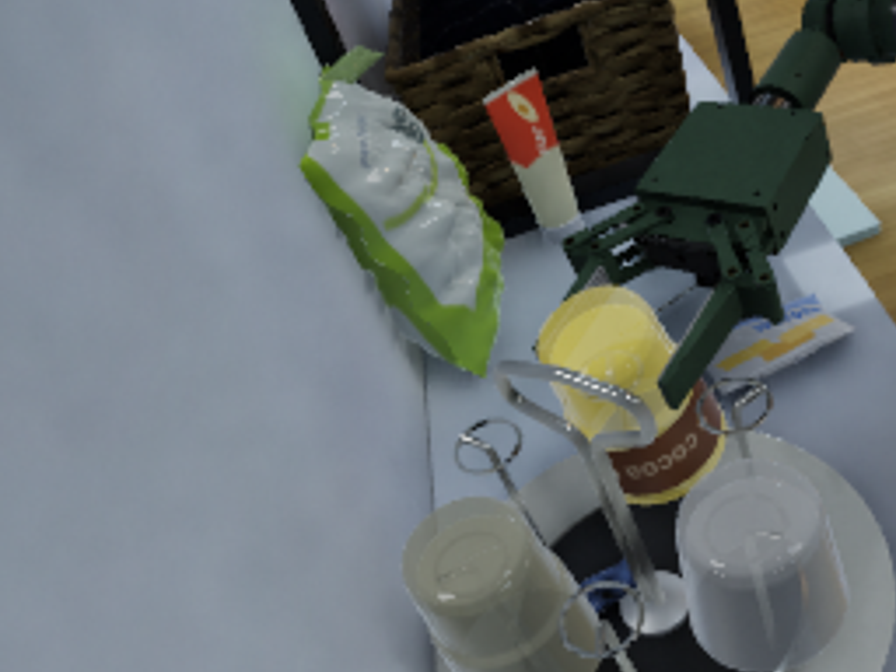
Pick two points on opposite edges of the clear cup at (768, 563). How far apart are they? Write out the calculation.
True span: about 6.9 cm
Edge pixels: (683, 579), (835, 552)
Apparent span = sqrt((835 - 683)^2 + (579 - 552)^2) = 154 px
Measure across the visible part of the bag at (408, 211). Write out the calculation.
True span: about 27.7 cm
Edge pixels: (322, 69), (492, 349)
Apparent span = sqrt((492 - 322)^2 + (349 - 69)^2) = 328 px
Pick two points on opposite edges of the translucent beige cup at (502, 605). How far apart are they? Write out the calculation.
True span: about 7.7 cm
Edge pixels: (437, 648), (563, 565)
Apparent span = sqrt((563 - 437)^2 + (648 - 565)^2) = 151 px
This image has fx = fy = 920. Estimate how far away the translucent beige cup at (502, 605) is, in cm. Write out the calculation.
Depth = focal length * true span / apparent span = 920 * 7.7 / 151 = 46.9 cm
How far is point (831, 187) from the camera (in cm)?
178.4
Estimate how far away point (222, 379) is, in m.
0.39
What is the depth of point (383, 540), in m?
0.53
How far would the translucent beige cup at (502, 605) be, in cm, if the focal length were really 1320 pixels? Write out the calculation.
Depth = focal length * true span / apparent span = 1320 * 7.7 / 151 = 67.3 cm
